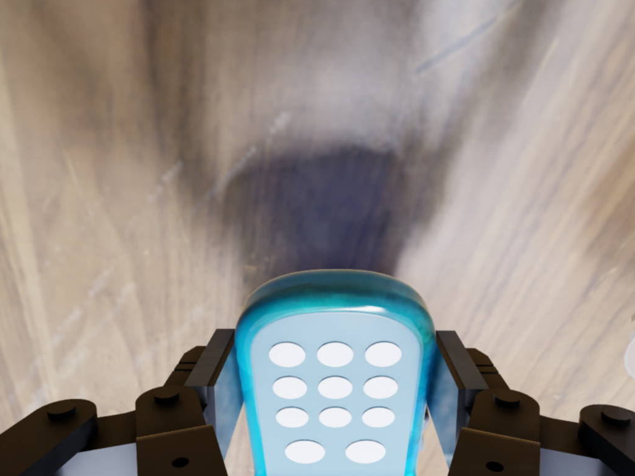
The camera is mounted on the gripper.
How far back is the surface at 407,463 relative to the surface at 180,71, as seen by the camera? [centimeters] 2.6
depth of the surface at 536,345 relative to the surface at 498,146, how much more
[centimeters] 5.2
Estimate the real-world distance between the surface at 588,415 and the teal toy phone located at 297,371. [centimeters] 6.8
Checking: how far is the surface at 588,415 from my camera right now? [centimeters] 10.2
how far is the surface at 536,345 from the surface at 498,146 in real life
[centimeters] 8.9
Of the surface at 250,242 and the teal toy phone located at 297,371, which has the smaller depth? teal toy phone located at 297,371
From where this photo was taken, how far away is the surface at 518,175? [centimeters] 15.7
